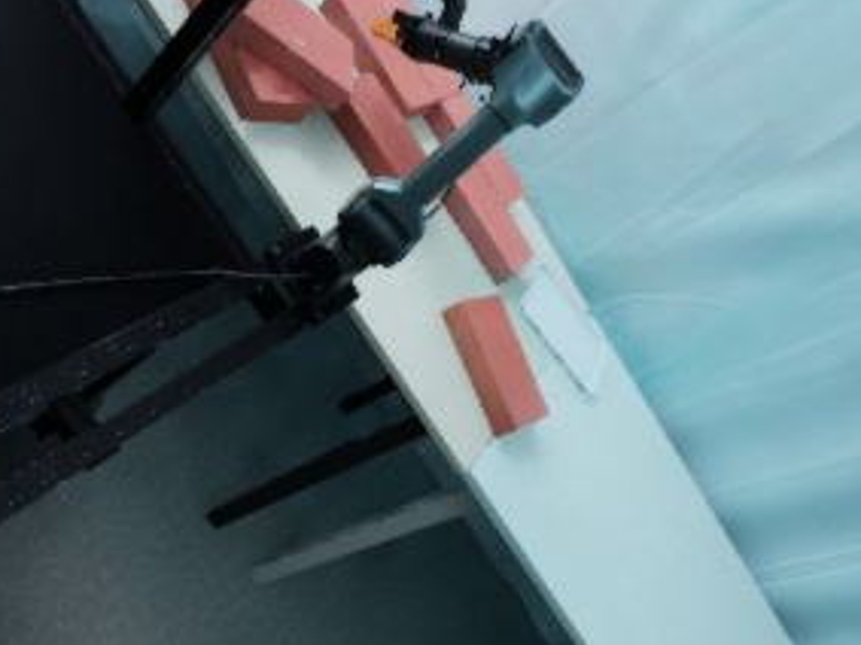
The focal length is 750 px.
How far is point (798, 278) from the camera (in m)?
1.54
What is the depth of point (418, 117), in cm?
146.9
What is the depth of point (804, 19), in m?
1.33
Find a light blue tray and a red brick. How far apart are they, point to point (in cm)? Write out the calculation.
Light blue tray: at (555, 320), depth ≈ 158.3 cm
Red brick: at (260, 104), depth ≈ 107.8 cm
Difference in the image plane ≈ 55.5 cm
Depth difference = 158.3 − 107.8 = 50.5 cm
Total distance = √(difference in the image plane² + depth difference²) = √(55.5² + 50.5²) = 75.0 cm
